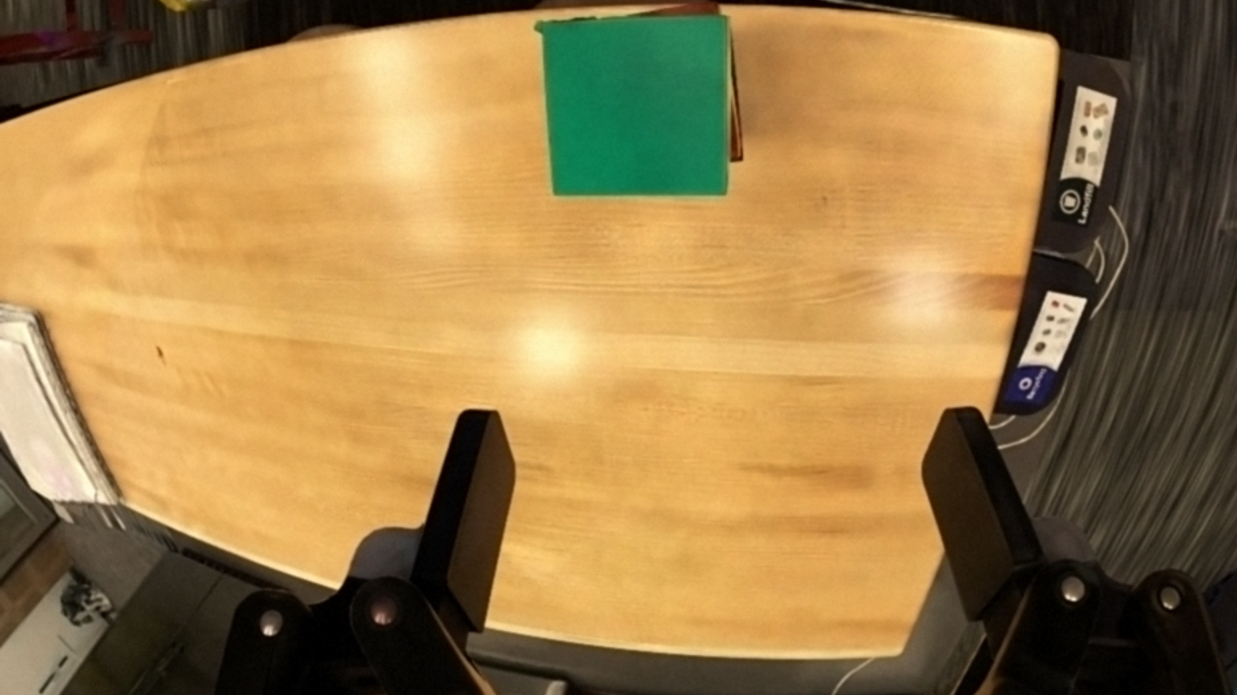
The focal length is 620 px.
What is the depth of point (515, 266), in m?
0.400
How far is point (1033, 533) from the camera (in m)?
0.083
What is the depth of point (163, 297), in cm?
45.3
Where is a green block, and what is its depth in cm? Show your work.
Location: (667, 96)
Endpoints: (546, 105), (731, 105)
Span in the image = 731 - 546 = 185 px
Physical span ≈ 4.5 cm
Distance from the camera = focal length * physical span / span in the image = 620 * 4.5 / 185 = 15.1 cm
